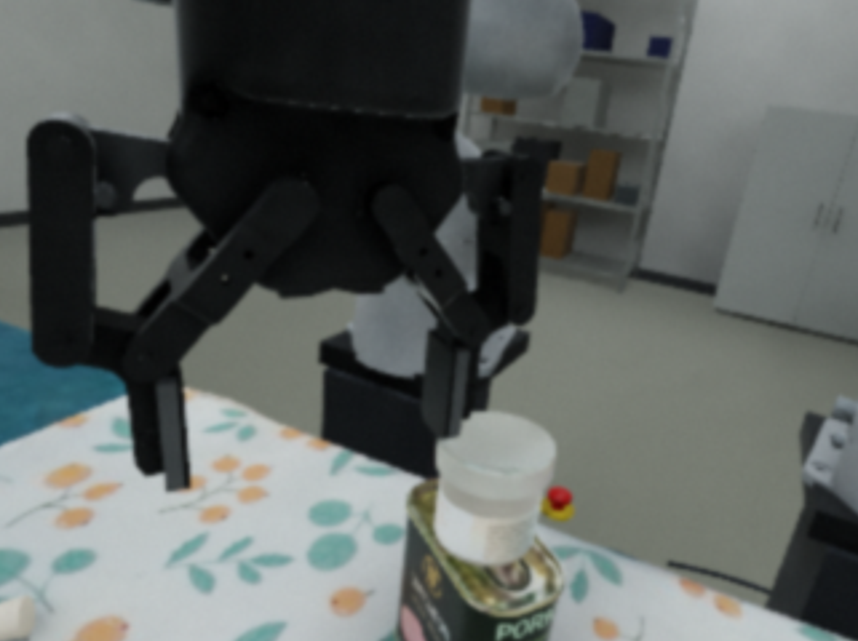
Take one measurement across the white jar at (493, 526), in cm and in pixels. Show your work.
Actual span ~ 4.6 cm
Opposite edges: (436, 517), (534, 533)
Apparent span = sqrt((534 - 436)**2 + (533 - 517)**2) = 99 px
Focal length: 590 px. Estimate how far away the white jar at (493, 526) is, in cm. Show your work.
Depth = focal length * actual span / apparent span = 590 * 4.6 / 99 = 27.4 cm
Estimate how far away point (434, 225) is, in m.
0.185
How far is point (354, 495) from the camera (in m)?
0.448
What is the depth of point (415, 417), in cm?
60.5
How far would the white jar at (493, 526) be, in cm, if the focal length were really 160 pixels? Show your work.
Depth = focal length * actual span / apparent span = 160 * 4.6 / 99 = 7.4 cm
